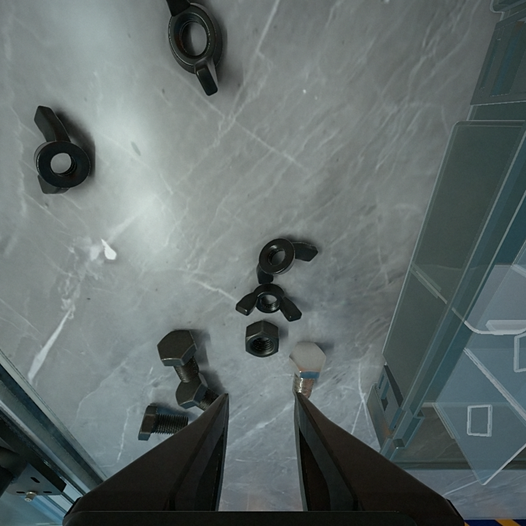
1. So how far is the black screw located at (x=182, y=358) from the black wing nut located at (x=261, y=290)?
about 7.0 cm
2. What does the black nut located at (x=252, y=345) measure across?
about 2.3 cm
3. distance the silver screw located at (x=305, y=372) and the black nut located at (x=252, y=345)
about 4.1 cm
4. How far into the scene is the black nut located at (x=252, y=345), counting from the camera?
about 17.6 cm
